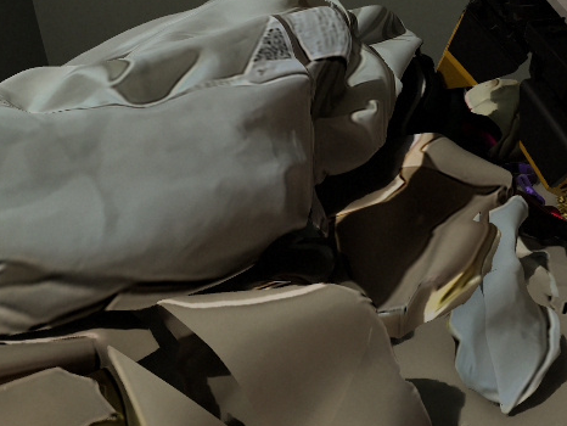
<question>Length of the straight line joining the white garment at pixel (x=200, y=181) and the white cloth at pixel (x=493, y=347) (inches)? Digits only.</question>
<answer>6.5</answer>
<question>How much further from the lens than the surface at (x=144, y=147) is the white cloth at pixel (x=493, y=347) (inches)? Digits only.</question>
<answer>2.3</answer>
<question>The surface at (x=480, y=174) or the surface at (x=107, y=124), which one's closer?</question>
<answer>surface at (x=107, y=124)</answer>
